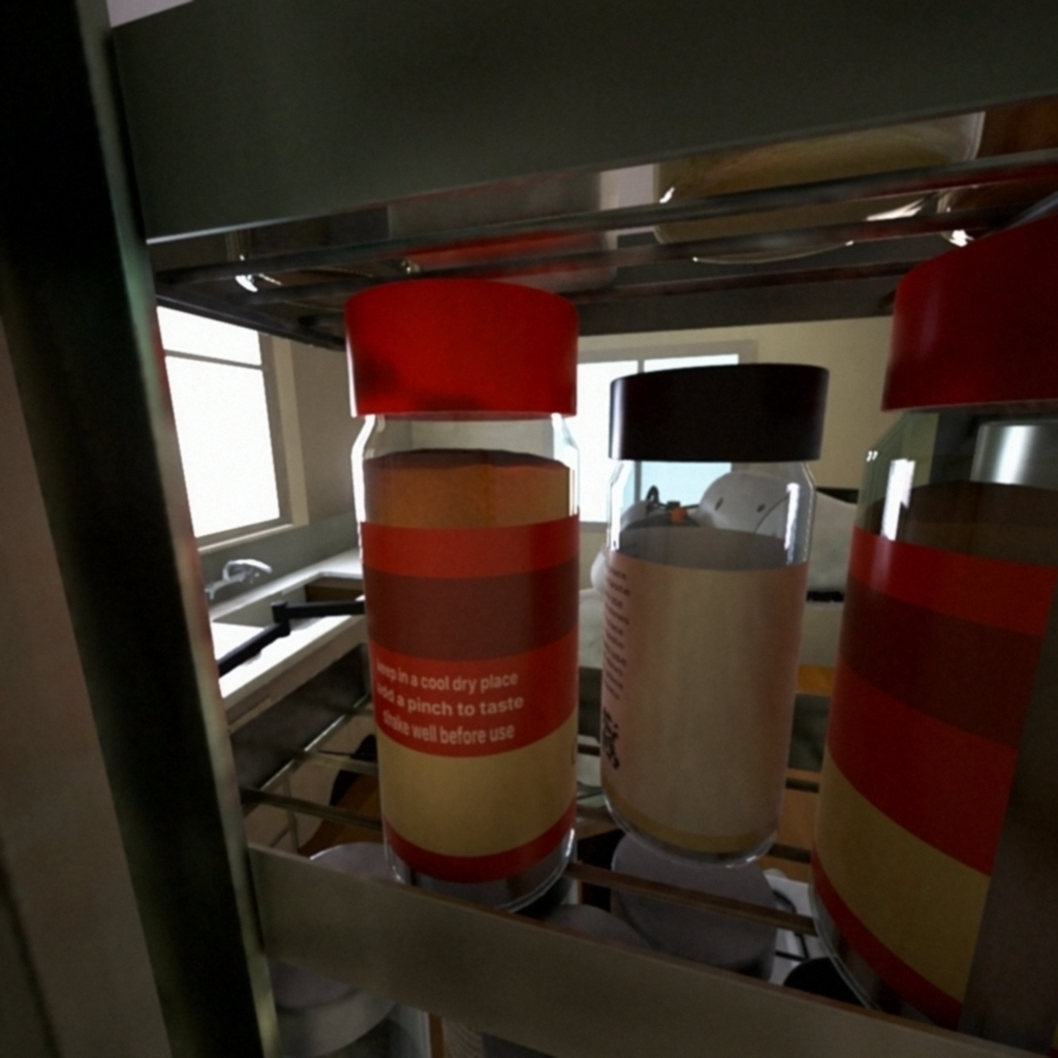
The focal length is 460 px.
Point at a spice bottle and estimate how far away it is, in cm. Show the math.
Position in the image: (718, 614)
Endpoints: (698, 867), (720, 364)
Apparent size = √((720 - 698)² + (867 - 364)²) = 503 px
True size ≈ 9.9 cm
Depth = focal length · true size / apparent size = 460 · 9.9 / 503 = 9.1 cm
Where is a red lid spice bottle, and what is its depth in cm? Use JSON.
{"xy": [487, 511], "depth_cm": 7.2}
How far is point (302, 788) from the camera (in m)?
1.665
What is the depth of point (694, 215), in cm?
6.9
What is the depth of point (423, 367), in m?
0.068
